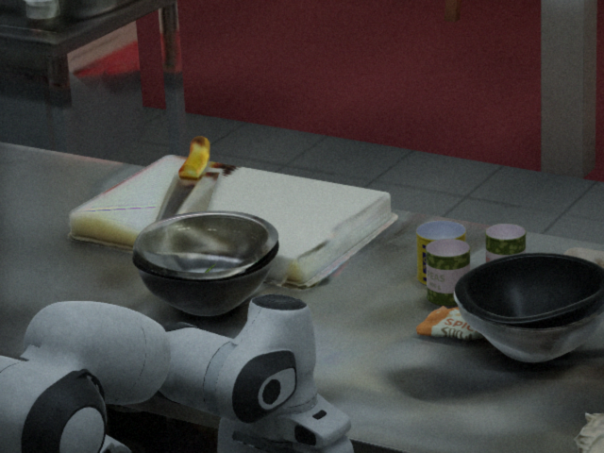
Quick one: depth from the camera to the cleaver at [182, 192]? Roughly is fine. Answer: 3.3 meters or so.
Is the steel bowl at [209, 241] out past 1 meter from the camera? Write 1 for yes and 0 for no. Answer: 1
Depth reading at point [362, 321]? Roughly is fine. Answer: Roughly 3.0 meters.
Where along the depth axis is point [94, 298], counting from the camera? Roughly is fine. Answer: About 3.1 meters from the camera.
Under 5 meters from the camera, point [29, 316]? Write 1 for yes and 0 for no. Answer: 1
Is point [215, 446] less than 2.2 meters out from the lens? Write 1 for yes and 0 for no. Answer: 0
